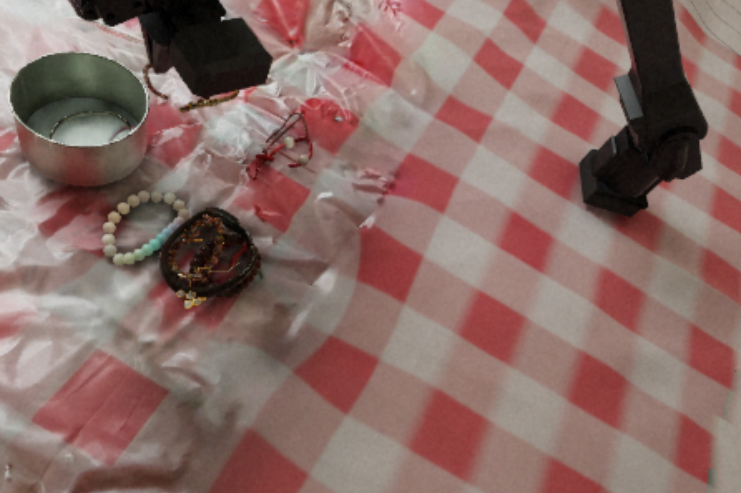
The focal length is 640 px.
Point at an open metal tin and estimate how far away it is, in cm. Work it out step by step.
Location: (98, 163)
Endpoints: (78, 51), (78, 185)
Span in pixels = 185 - 51 = 134 px
Physical span ≈ 11.2 cm
Distance = focal length × physical span / span in pixels = 640 × 11.2 / 134 = 53.5 cm
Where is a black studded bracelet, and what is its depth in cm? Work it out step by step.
Location: (213, 213)
Endpoints: (168, 285), (245, 227)
Span in pixels = √((245 - 168)² + (285 - 227)²) = 96 px
Physical span ≈ 7.9 cm
Distance = focal length × physical span / span in pixels = 640 × 7.9 / 96 = 52.7 cm
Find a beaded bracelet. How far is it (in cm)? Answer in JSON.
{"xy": [185, 213], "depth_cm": 52.4}
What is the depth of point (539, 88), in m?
0.781
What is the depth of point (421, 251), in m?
0.593
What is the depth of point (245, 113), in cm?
61.3
